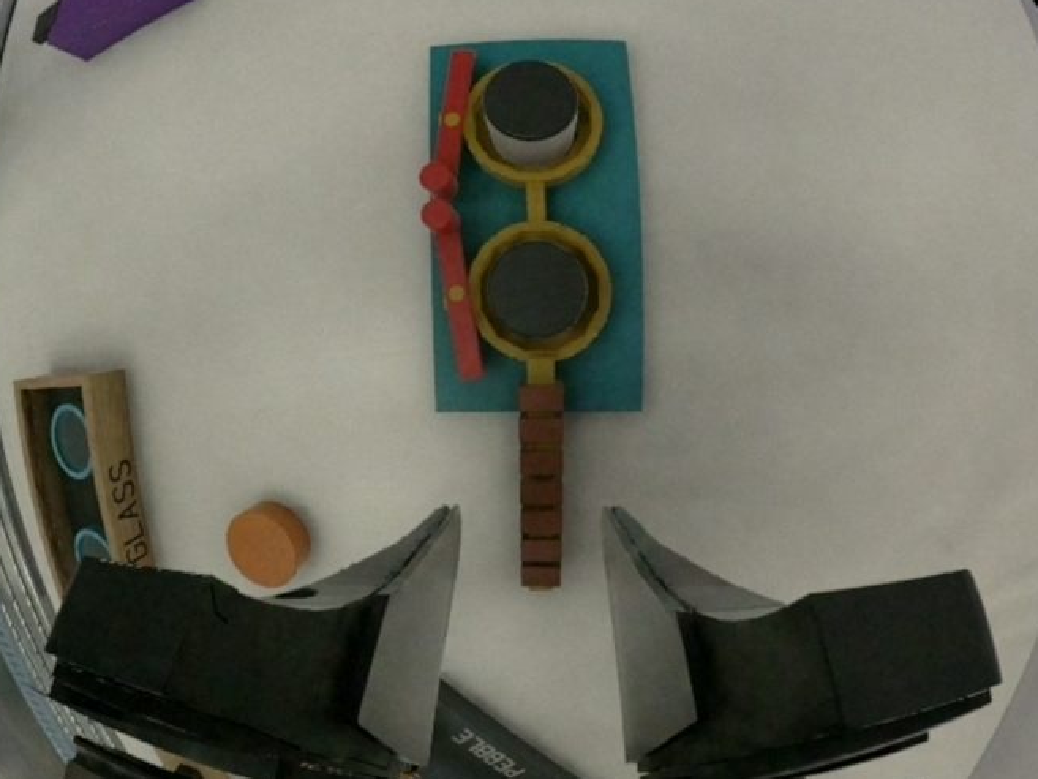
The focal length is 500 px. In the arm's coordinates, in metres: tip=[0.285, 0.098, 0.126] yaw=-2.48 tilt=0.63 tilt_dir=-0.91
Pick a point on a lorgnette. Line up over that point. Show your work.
Lorgnette: at (433, 176)
Going straight down, the gripper lands at: (537, 469)
Gap right in the picture: about -0.029 m
Gap up in the picture: about 0.096 m
Picture right, in the arm's axes = (cos(yaw), sin(yaw)) = (cos(-2.48), sin(-2.48)) = (-0.789, -0.614)
Picture up, in the arm's axes = (-sin(yaw), cos(yaw)) = (0.614, -0.789)
Move = gap right * picture right + gap up * picture up = -0.029 * (-0.789, -0.614) + 0.096 * (0.614, -0.789) = (0.082, -0.058) m
New position = tip + move = (0.285, 0.098) + (0.082, -0.058) = (0.367, 0.040) m
Length of the move = sqrt(0.082^2 + (-0.058)^2) = 0.100 m
Already lined up (within 0.02 m)? 0.100 >= 0.02, so no
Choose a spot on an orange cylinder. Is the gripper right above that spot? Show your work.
Orange cylinder: at (263, 536)
Going straight down, the gripper lands at: (537, 469)
Gap right in the picture: about -0.112 m
Gap up in the picture: about -0.032 m
Picture right, in the arm's axes = (cos(yaw), sin(yaw)) = (cos(-2.48), sin(-2.48)) = (-0.789, -0.614)
Picture up, in the arm's axes = (-sin(yaw), cos(yaw)) = (0.614, -0.789)
Move = gap right * picture right + gap up * picture up = -0.112 * (-0.789, -0.614) + (-0.032) * (0.614, -0.789) = (0.069, 0.094) m
New position = tip + move = (0.285, 0.098) + (0.069, 0.094) = (0.354, 0.192) m
Length of the move = sqrt(0.069^2 + 0.094^2) = 0.117 m
Lined up (within 0.02 m)? 0.117 >= 0.02, so no
